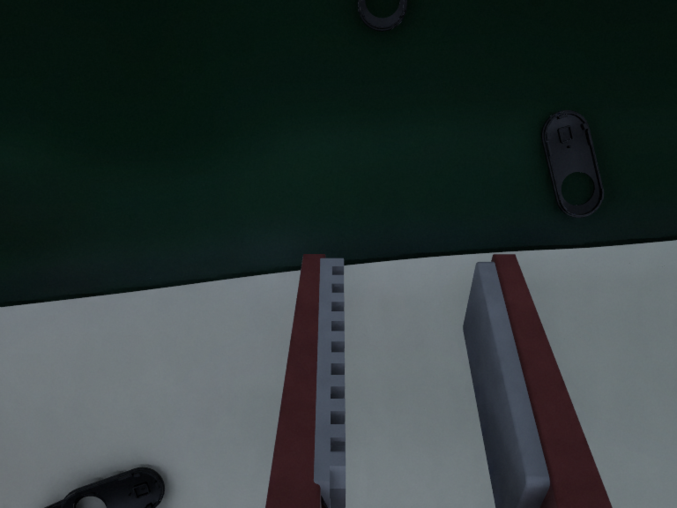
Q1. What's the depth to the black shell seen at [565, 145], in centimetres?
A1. about 19.1 cm

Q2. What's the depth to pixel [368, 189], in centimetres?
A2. about 19.5 cm

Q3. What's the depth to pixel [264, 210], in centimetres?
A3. about 19.6 cm

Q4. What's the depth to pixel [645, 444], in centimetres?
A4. about 19.9 cm

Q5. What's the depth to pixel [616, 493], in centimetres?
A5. about 20.2 cm

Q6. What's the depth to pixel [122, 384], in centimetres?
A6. about 19.8 cm

